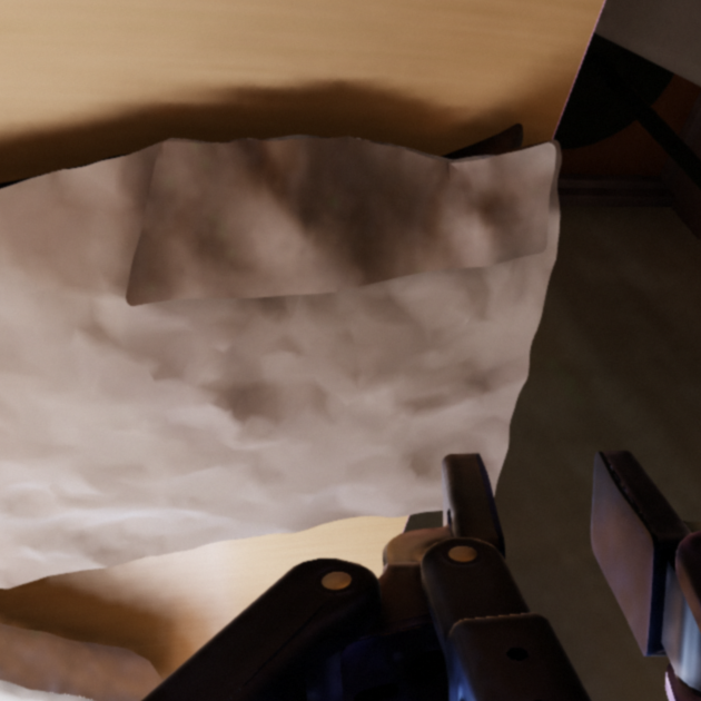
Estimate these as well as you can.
Input: At what distance from the camera does pixel (51, 371) appear (millimeters)?
Output: 179
Input: How far back from the lens is the crumpled paper located at (69, 322) (millimeters)?
Output: 172
Input: What is the true 3D distance from pixel (423, 262) to the crumpled paper located at (69, 322) (millimeters)?
Output: 74
Input: 300mm — is pixel (674, 15) closer than that to the camera?
Output: Nope
